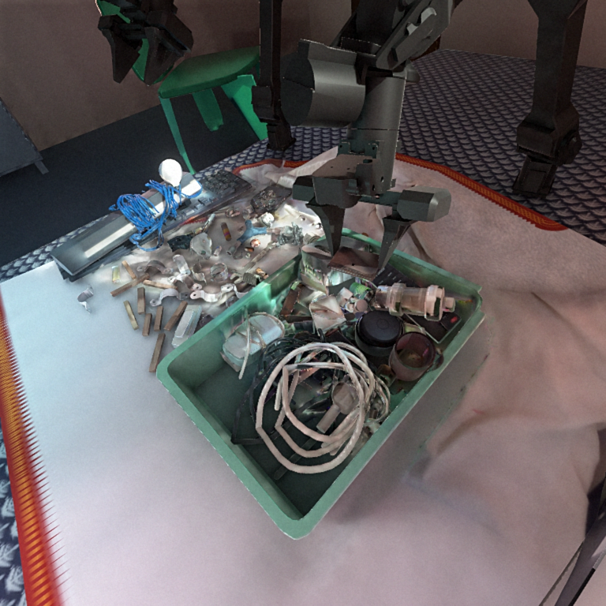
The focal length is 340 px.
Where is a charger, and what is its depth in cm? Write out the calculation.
Pixel: (260, 330)
Edge pixels: (230, 359), (276, 314)
Size in the image = √((276 − 230)² + (359 − 314)²) = 64 px
True size ≈ 9.7 cm
Distance = focal length × true size ÷ size in the image = 340 × 9.7 ÷ 64 = 51.5 cm
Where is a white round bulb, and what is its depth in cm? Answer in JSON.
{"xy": [169, 167], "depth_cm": 70.0}
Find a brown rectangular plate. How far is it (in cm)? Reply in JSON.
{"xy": [343, 259], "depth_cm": 45.4}
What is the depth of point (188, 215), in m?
0.774
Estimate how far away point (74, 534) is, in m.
0.388
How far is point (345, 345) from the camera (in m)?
0.440
